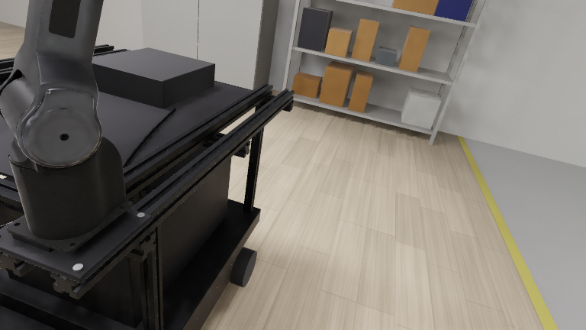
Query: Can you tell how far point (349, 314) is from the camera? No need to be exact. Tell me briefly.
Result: Its depth is about 1.25 meters.
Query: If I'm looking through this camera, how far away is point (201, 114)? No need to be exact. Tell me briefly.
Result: 0.82 meters or so.
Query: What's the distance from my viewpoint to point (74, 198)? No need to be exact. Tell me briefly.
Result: Roughly 0.33 meters.
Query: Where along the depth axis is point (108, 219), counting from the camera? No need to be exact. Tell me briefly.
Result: I'd estimate 0.38 meters.
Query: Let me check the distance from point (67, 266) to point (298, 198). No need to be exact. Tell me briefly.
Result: Around 1.55 meters, point to point.
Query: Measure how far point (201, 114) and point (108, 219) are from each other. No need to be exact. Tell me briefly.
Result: roughly 0.48 meters
